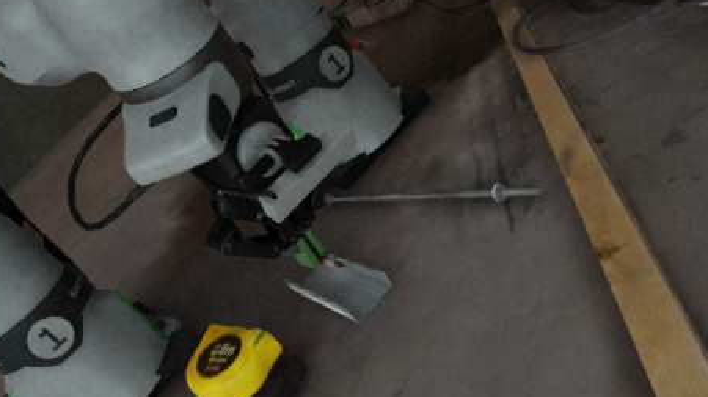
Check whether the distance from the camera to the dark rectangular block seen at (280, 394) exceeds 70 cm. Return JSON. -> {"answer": false}
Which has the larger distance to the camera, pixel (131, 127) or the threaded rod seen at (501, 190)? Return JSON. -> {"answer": "threaded rod seen at (501, 190)"}
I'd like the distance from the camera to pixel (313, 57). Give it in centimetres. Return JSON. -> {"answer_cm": 75.2}
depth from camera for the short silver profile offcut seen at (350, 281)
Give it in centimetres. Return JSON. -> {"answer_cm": 62.2}
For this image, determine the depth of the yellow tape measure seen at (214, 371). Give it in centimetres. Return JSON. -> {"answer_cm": 52.3}
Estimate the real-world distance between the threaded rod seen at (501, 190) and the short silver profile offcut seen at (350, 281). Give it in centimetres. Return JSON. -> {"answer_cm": 16.7}
